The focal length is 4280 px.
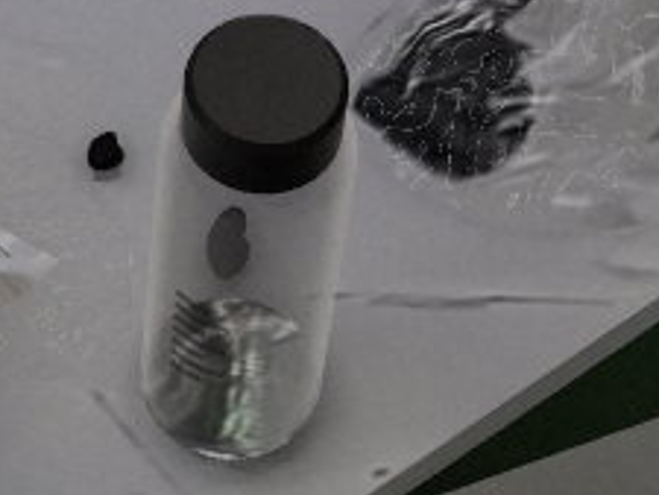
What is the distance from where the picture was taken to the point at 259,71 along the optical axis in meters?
1.489

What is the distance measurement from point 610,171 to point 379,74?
0.340ft

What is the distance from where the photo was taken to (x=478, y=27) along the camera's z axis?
69.64 inches

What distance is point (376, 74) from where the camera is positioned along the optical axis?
5.786 ft

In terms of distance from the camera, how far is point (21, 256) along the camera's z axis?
65.29 inches

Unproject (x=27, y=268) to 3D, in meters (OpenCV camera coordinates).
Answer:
(-0.117, 0.008, 1.655)

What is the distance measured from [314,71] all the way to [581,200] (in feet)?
0.907

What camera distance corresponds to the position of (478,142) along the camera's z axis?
5.726 ft

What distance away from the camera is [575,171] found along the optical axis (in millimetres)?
1744

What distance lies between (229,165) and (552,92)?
297 millimetres

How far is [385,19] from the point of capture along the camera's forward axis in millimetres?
1781

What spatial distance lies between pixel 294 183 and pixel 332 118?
0.029 m

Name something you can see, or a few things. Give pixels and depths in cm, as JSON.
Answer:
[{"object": "clear bag", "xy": [651, 95], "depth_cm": 176.1}, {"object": "clear bottle", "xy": [232, 311], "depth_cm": 156.2}]

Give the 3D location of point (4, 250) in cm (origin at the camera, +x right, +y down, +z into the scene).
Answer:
(-12.6, 0.1, 165.9)

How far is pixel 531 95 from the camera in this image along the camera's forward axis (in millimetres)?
1756
